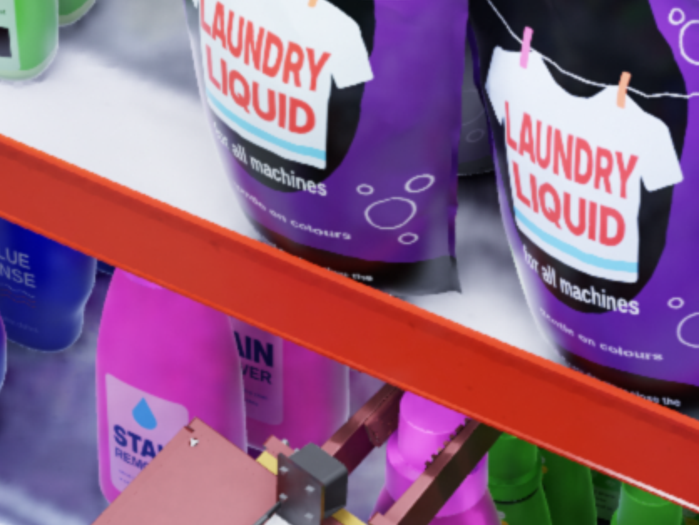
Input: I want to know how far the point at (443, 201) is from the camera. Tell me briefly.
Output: That's 1.37m.
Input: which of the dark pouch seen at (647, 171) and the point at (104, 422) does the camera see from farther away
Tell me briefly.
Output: I'd go with the point at (104, 422).
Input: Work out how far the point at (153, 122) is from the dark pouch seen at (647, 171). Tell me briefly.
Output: It comes to 0.30m.
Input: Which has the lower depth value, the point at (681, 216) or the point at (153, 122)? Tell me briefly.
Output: The point at (681, 216).
